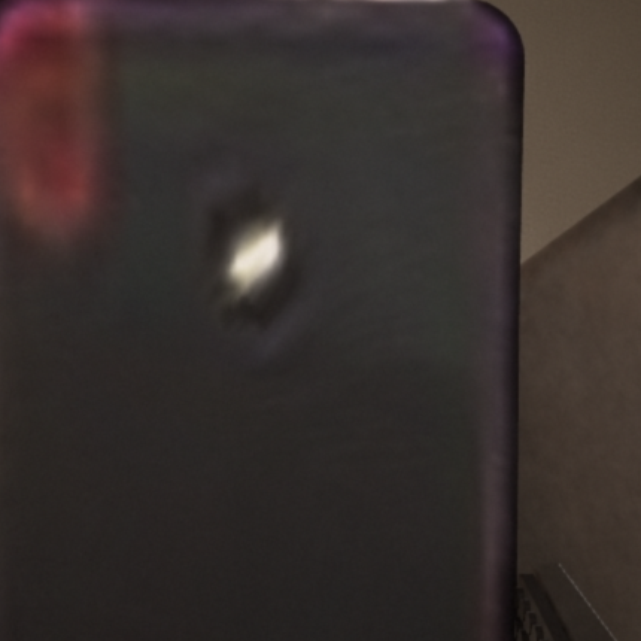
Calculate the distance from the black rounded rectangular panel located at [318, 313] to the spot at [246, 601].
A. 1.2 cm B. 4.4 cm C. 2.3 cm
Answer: B.
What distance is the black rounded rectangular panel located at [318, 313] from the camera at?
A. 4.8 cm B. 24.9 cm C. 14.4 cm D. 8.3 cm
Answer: C.
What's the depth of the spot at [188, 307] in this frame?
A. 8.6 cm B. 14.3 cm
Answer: B.
